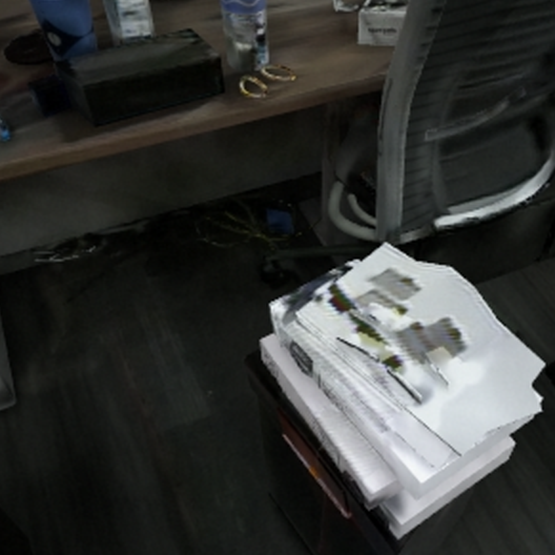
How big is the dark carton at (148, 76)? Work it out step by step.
Physical span ≈ 22.9 cm
Opposite edges: (68, 96), (221, 58)
Span in pixels = √((221 - 68)² + (96 - 58)²) = 158 px
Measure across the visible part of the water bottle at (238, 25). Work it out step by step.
Physical span ≈ 6.8 cm
Opposite edges: (223, 27), (266, 24)
Span in pixels = √((266 - 223)² + (27 - 24)²) = 43 px
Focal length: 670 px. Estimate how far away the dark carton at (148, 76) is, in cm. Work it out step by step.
Depth = focal length × physical span / span in pixels = 670 × 22.9 / 158 = 97.1 cm
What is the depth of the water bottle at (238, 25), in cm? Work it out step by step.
Depth = focal length × physical span / span in pixels = 670 × 6.8 / 43 = 106.0 cm
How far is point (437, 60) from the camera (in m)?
1.023
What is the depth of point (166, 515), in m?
1.426
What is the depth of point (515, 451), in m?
1.570
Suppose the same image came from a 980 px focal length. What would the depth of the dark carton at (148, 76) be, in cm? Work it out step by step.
Depth = focal length × physical span / span in pixels = 980 × 22.9 / 158 = 142.0 cm
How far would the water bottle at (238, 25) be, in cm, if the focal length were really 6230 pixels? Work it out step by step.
Depth = focal length × physical span / span in pixels = 6230 × 6.8 / 43 = 985.2 cm
